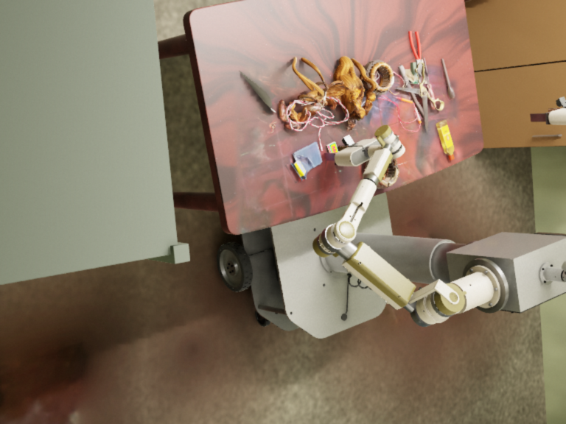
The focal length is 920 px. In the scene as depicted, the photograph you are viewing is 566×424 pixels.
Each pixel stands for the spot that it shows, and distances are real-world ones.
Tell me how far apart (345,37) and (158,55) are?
1681 mm

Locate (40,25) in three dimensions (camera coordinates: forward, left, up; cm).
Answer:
(137.1, 36.1, 27.8)

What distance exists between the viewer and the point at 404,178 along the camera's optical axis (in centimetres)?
326.3

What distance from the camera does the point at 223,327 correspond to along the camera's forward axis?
145.45 inches

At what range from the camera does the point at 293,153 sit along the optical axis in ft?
9.730

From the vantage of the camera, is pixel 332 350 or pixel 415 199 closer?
pixel 332 350

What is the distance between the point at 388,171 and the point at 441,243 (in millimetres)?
312

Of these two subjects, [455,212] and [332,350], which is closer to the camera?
[332,350]

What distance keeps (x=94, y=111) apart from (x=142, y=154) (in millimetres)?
105

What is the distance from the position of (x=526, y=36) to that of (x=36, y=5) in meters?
3.117

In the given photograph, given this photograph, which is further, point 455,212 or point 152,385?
point 455,212

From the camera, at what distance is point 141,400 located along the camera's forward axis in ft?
11.459

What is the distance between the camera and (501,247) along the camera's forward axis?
9.292 feet

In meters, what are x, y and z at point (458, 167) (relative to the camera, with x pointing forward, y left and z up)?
(4.442, -0.848, 0.215)

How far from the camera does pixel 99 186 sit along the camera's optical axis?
143.6 centimetres

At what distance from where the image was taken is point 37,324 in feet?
10.644

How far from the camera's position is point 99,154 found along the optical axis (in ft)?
4.705
